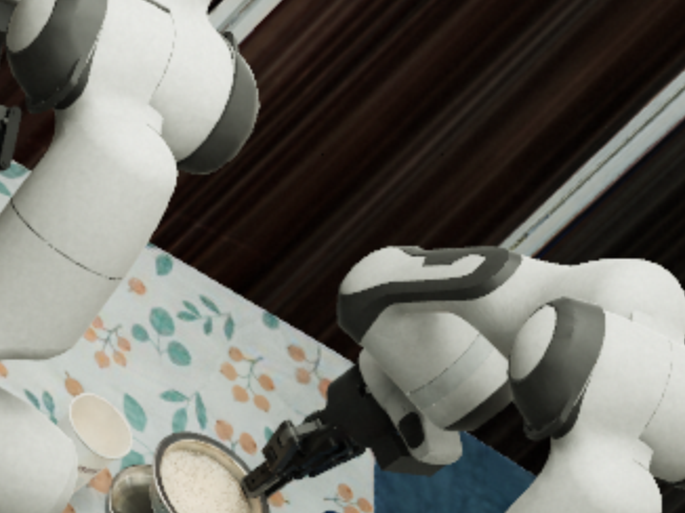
**Question:** Nearer to camera: the surface at (82, 162), or the surface at (324, 352)?
**Answer:** the surface at (82, 162)

**Question:** Estimate the camera's range to the surface at (288, 448).
**Answer:** 4.26 m

**Question:** So is the surface at (538, 490) further from the camera than 5 m, would you say?
**Answer:** no

**Question:** Please tell me the depth of the surface at (372, 331) as seen from the camera.
**Answer:** 4.12 m

**Question:** From where this photo was taken, how far away is the surface at (583, 436)?
**Answer:** 3.74 m

**Question:** Depth estimate for the surface at (606, 488), please.
**Answer:** 3.71 m

